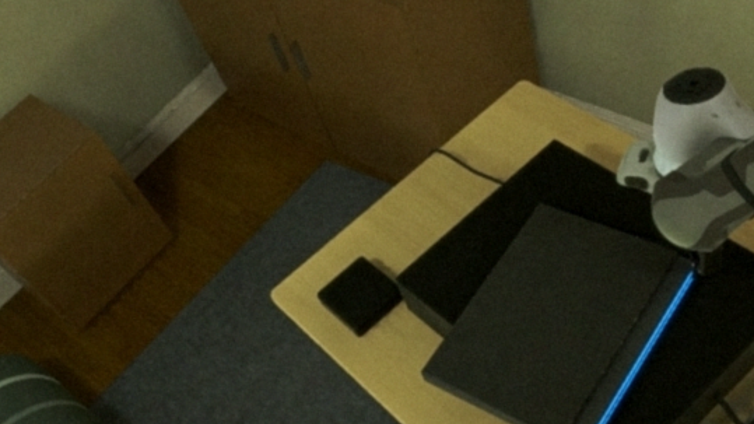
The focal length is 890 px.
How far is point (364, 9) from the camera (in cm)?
224.5
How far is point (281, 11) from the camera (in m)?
2.550
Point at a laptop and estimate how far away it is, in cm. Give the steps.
Pixel: (584, 304)
Opposite edges: (486, 277), (637, 368)
Apparent size = √((637 − 486)² + (368 − 277)²) = 176 px
True size ≈ 26.3 cm
Depth = focal length × true size ÷ apparent size = 890 × 26.3 ÷ 176 = 133.0 cm
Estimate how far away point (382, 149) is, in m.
2.790
